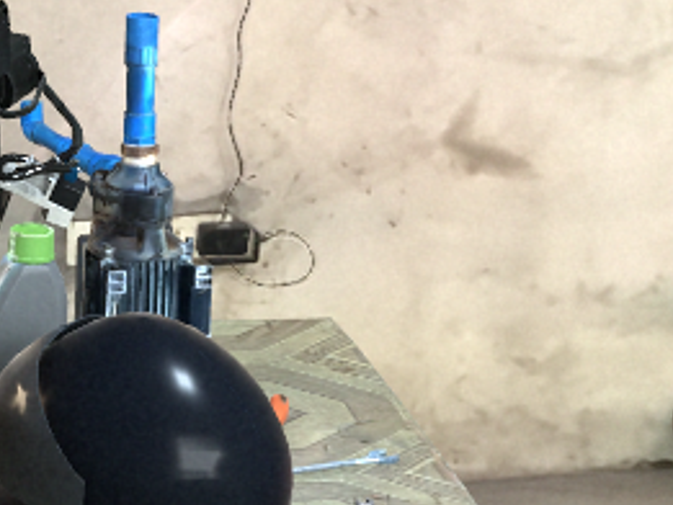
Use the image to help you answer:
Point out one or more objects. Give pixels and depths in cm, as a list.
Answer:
- dark motorcycle helmet (143,434): 329.9 cm
- water pump (127,258): 386.3 cm

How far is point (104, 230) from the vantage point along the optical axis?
3.897 meters

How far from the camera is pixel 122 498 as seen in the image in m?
3.301

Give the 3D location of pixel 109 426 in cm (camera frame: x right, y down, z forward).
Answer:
(-19.9, 15.3, 330.7)

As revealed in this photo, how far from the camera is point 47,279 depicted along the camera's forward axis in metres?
3.688

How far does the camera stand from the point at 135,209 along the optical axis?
3860 mm

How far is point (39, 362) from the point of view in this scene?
11.138 ft

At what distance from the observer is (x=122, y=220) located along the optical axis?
3.868 m

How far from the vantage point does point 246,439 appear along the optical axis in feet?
10.907

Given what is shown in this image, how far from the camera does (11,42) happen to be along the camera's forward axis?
12.568ft

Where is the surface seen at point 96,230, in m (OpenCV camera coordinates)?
(-0.248, -0.023, 3.897)

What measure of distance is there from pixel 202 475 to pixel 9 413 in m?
0.194

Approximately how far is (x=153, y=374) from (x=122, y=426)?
0.055 m
